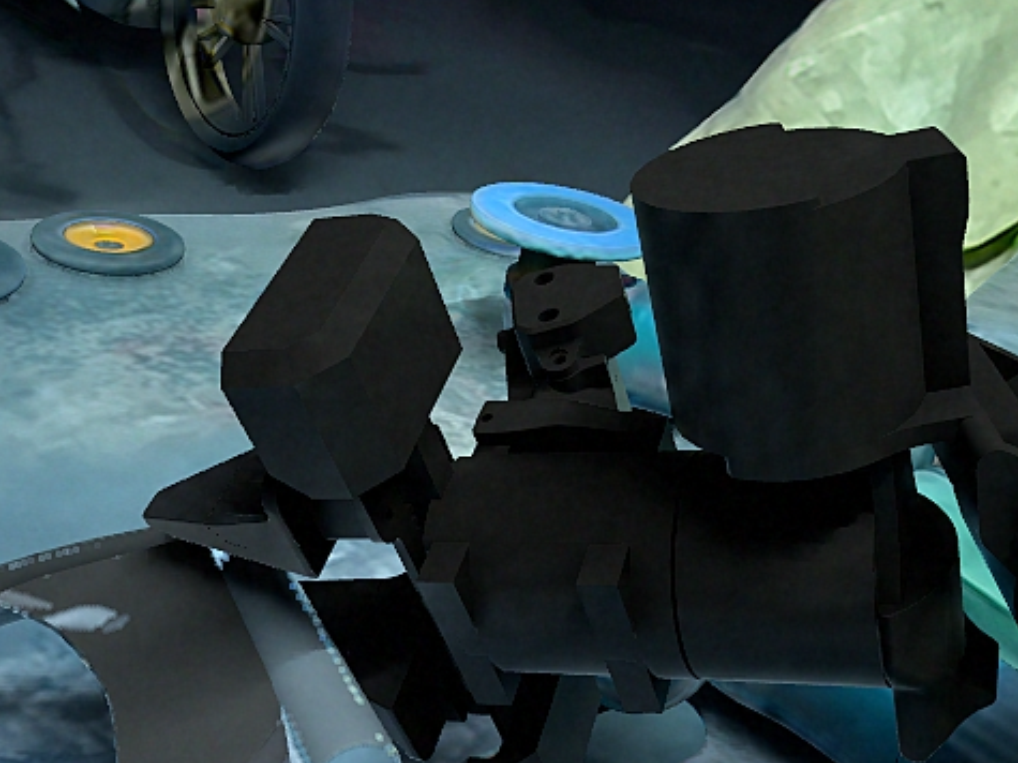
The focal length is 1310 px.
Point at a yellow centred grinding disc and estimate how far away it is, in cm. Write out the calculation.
Location: (142, 258)
Opposite edges: (32, 243), (184, 243)
Size in pixels = 184 - 32 = 152 px
Physical size ≈ 8.2 cm
Depth = focal length * physical size / size in pixels = 1310 * 8.2 / 152 = 70.7 cm
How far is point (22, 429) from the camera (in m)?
0.577
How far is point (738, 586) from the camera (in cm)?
29.4
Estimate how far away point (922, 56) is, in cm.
142.6
